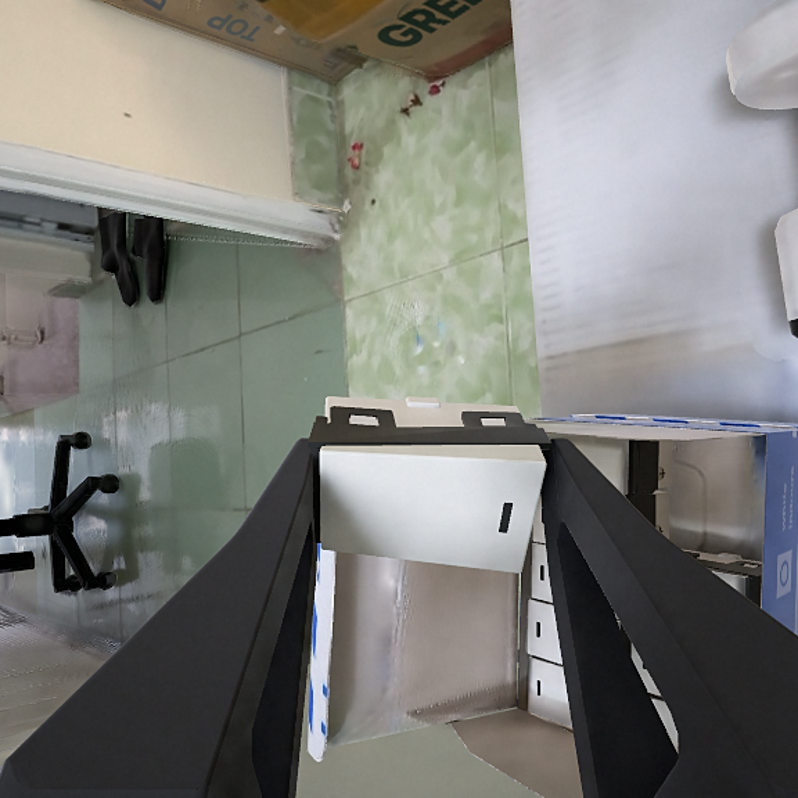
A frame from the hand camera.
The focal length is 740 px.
Compute the depth of the switch module at x=464, y=457 in camera coordinates. Tell me briefly.
=> Looks like 4.8in.
Edge to edge, how wide is the switch module at x=464, y=457? Tell me briefly.
=> 1.5in, roughly.
